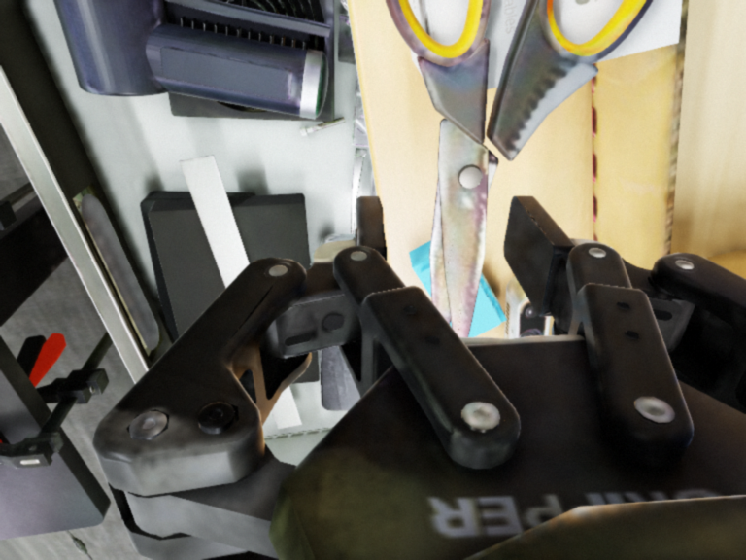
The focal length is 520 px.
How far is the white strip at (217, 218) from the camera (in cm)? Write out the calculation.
Physical span ≈ 2.6 cm
Edge pixels: (202, 224), (233, 214)
Apparent span = √((233 - 202)² + (224 - 214)²) = 33 px
Distance from the camera = focal length × physical span / apparent span = 520 × 2.6 / 33 = 41.0 cm
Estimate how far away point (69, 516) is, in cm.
65.8
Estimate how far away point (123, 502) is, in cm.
8.3
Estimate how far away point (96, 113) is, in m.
0.41
